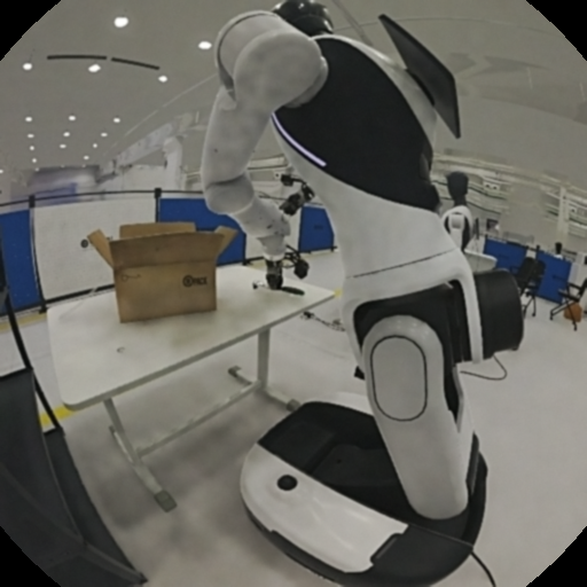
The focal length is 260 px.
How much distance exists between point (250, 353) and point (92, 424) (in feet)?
3.610

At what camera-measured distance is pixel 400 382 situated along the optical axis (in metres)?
0.369

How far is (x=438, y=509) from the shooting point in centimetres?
35.1

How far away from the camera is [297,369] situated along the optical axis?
1.567m

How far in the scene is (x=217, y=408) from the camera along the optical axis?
3.473 feet

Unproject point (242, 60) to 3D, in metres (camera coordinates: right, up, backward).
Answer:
(-0.056, 0.257, -0.198)

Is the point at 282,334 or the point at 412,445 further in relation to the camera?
the point at 282,334

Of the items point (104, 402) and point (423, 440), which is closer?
point (423, 440)

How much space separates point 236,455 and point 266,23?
1246mm

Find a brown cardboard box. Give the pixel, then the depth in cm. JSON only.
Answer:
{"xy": [173, 271], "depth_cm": 67.1}

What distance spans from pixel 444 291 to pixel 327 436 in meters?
0.669

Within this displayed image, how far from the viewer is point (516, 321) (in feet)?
0.944

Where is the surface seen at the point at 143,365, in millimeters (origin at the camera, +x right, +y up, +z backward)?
(-319, -153, -472)

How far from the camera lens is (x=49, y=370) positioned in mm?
1086

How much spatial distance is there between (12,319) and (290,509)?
1122mm

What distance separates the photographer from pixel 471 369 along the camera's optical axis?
1.588 m

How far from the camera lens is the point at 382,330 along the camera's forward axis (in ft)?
1.237

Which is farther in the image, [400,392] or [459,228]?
[459,228]
